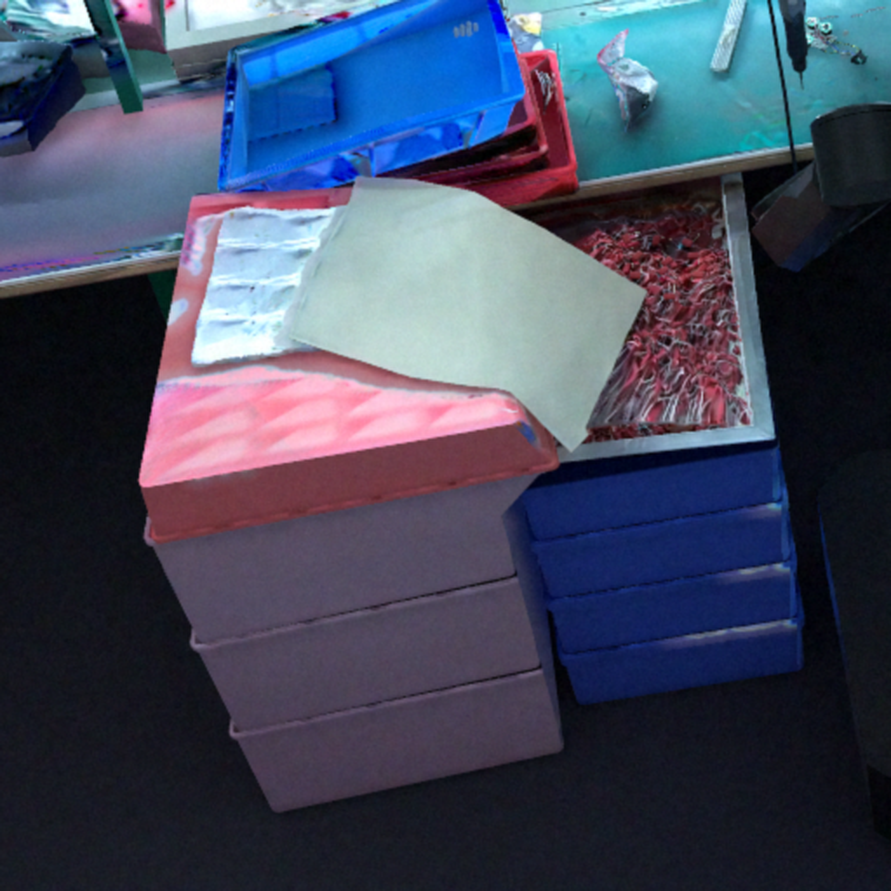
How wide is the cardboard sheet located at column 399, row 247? 0.44 meters
